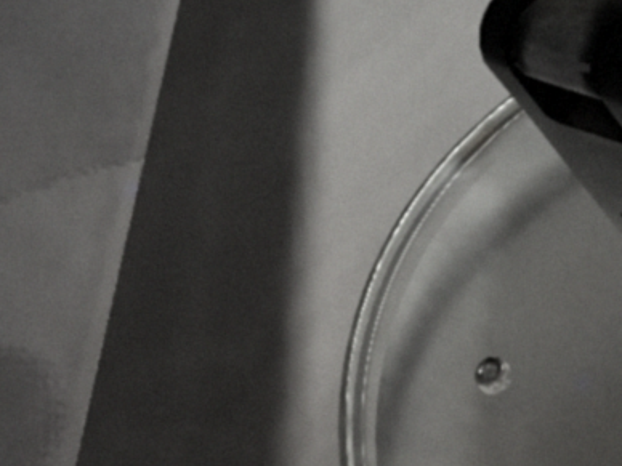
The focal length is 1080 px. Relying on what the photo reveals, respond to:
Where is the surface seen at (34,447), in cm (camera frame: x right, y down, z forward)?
(-3.0, 2.3, 11.8)

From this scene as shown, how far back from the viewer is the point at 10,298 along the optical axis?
0.394ft

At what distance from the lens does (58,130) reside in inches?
5.45

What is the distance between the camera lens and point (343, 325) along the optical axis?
329mm

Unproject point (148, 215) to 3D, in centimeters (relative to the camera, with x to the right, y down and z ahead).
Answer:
(-6.0, -0.7, 40.1)

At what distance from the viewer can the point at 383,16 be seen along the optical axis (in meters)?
0.431

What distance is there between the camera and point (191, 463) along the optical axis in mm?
316

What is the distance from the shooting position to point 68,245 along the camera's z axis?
5.29 inches

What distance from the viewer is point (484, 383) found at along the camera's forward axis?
0.240 meters

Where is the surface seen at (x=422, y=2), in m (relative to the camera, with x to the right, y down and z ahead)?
(0.045, -0.093, 0.428)

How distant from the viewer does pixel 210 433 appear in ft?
1.052

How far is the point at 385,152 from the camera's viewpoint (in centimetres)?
37.5
